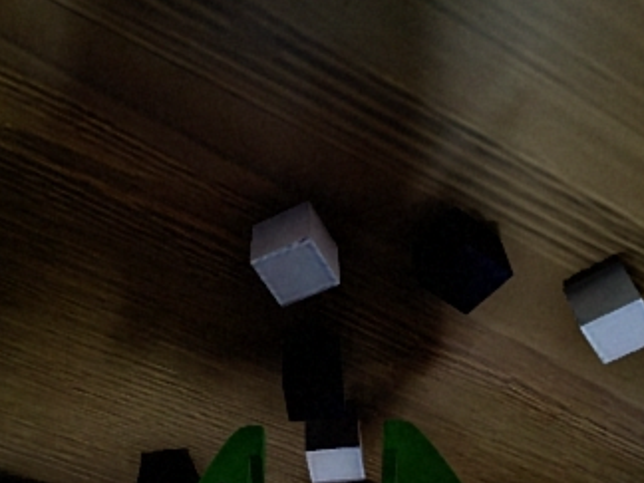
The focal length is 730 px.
(1) I need the actual distance from the white cube at (625, 315) to pixel (583, 472), not the on-screen one. [metres] Number only.
Solution: 0.057
(2) I need the actual distance from pixel (82, 436) to pixel (126, 32), not the on-screen one. [metres] Number only.
Solution: 0.090
(3) I need the actual distance from pixel (142, 326) to pixel (46, 450), not the on-screen one. [metres] Number only.
Solution: 0.044
(4) I need the actual distance from pixel (189, 283) to pixel (46, 100), not the on-screen one. [metres] Number only.
Solution: 0.040
(5) what is distance of the white cube at (625, 315) to the camera
[metres] Number only.
Solution: 0.123
(6) I want to know how far pixel (583, 472) is from the camera. [metres] Number only.
Solution: 0.164
(7) Could you estimate how far pixel (126, 32) is from the camera in metres? Number only.
Solution: 0.104
